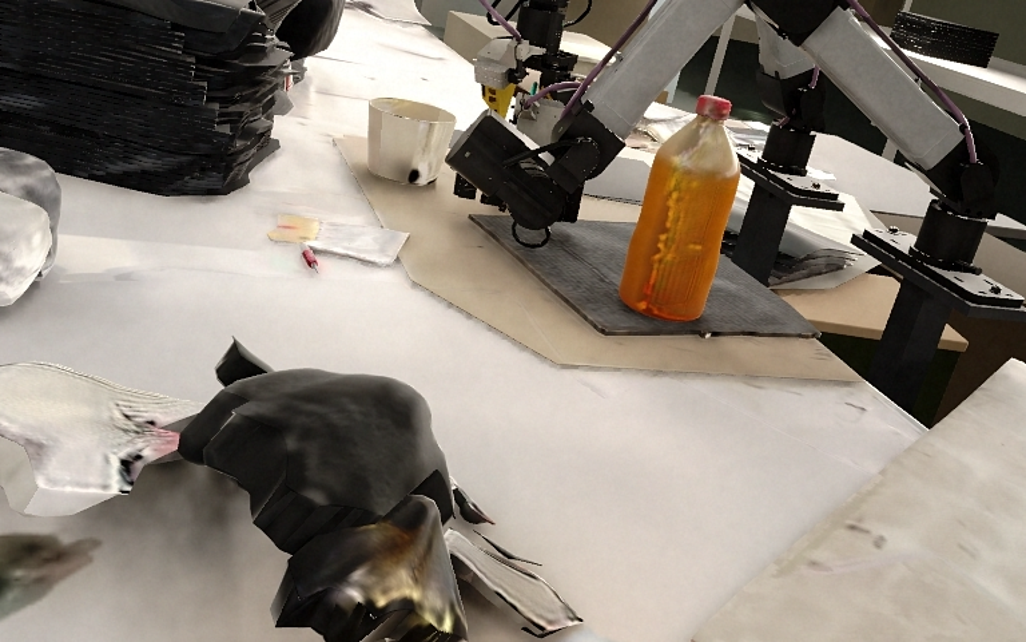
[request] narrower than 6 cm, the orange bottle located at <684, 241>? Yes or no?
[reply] no
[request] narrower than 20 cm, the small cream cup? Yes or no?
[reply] yes
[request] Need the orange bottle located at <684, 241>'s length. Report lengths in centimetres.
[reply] 20.0 cm
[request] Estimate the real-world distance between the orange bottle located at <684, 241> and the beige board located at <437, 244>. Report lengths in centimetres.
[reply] 27.7 cm
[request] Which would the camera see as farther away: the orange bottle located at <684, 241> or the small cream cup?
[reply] the small cream cup
